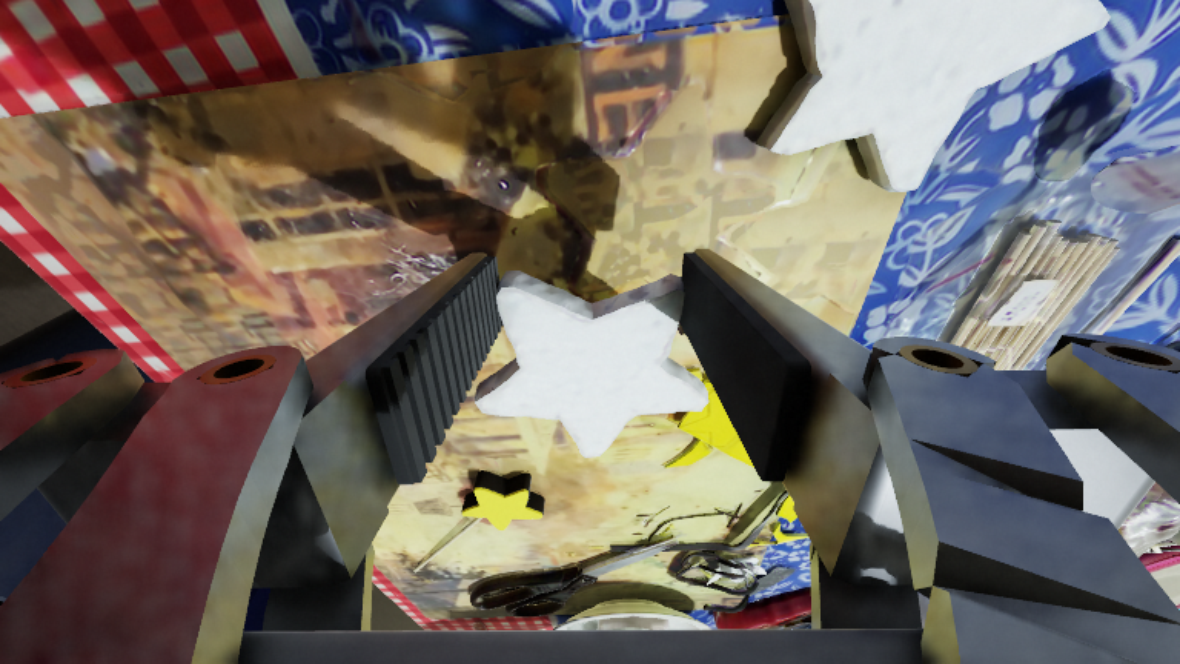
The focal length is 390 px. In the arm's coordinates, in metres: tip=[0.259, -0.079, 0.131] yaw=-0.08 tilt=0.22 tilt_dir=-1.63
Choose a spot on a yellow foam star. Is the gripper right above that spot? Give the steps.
Yellow foam star: at (521, 501)
Spot straight below the gripper: (590, 228)
Gap right in the picture ~ -0.047 m
Gap up in the picture ~ -0.169 m
Picture right, in the arm's axes = (cos(yaw), sin(yaw)) = (cos(-0.08), sin(-0.08)) = (0.997, -0.080)
Picture up, in the arm's axes = (-sin(yaw), cos(yaw)) = (0.080, 0.997)
Move = gap right * picture right + gap up * picture up = -0.047 * (0.997, -0.080) + (-0.169) * (0.080, 0.997) = (-0.060, -0.165) m
Target = tip + move = (0.259, -0.079) + (-0.060, -0.165) = (0.199, -0.244) m
Length of the move = sqrt((-0.060)**2 + (-0.165)**2) = 0.176 m
Lined up (within 0.02 m)? 0.176 >= 0.02, so no
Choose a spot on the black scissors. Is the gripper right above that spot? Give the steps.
Black scissors: at (535, 586)
Spot straight below the gripper: (590, 228)
Gap right in the picture ~ -0.053 m
Gap up in the picture ~ -0.307 m
Picture right, in the arm's axes = (cos(yaw), sin(yaw)) = (cos(-0.08), sin(-0.08)) = (0.997, -0.080)
Picture up, in the arm's axes = (-sin(yaw), cos(yaw)) = (0.080, 0.997)
Move = gap right * picture right + gap up * picture up = -0.053 * (0.997, -0.080) + (-0.307) * (0.080, 0.997) = (-0.077, -0.302) m
Target = tip + move = (0.259, -0.079) + (-0.077, -0.302) = (0.182, -0.381) m
Length of the move = sqrt((-0.077)**2 + (-0.302)**2) = 0.312 m
Lined up (within 0.02 m)? 0.312 >= 0.02, so no
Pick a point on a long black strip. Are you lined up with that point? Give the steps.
Long black strip: at (727, 547)
Spot straight below the gripper: (590, 228)
Gap right in the picture ~ 0.099 m
Gap up in the picture ~ -0.256 m
Picture right, in the arm's axes = (cos(yaw), sin(yaw)) = (cos(-0.08), sin(-0.08)) = (0.997, -0.080)
Picture up, in the arm's axes = (-sin(yaw), cos(yaw)) = (0.080, 0.997)
Move = gap right * picture right + gap up * picture up = 0.099 * (0.997, -0.080) + (-0.256) * (0.080, 0.997) = (0.078, -0.263) m
Target = tip + move = (0.259, -0.079) + (0.078, -0.263) = (0.337, -0.342) m
Length of the move = sqrt(0.078**2 + (-0.263)**2) = 0.274 m
Lined up (within 0.02 m)? 0.274 >= 0.02, so no
